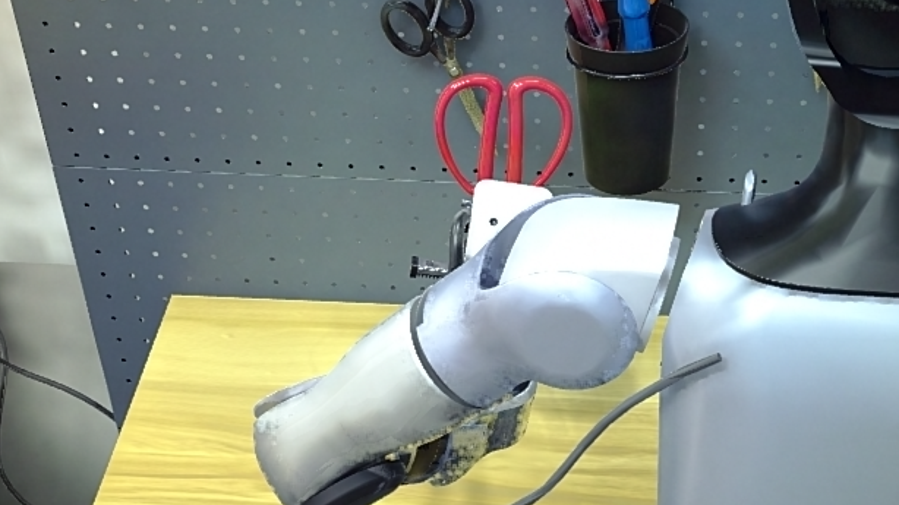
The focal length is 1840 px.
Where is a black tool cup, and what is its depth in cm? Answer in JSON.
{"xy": [611, 154], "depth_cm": 128.8}
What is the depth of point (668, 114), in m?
1.281
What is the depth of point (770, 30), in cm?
133.3
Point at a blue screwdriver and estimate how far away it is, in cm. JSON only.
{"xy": [634, 18], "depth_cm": 125.4}
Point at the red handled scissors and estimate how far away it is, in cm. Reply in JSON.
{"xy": [494, 98], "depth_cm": 123.9}
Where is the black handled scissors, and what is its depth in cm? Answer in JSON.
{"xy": [447, 34], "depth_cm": 133.3}
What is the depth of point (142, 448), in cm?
143.0
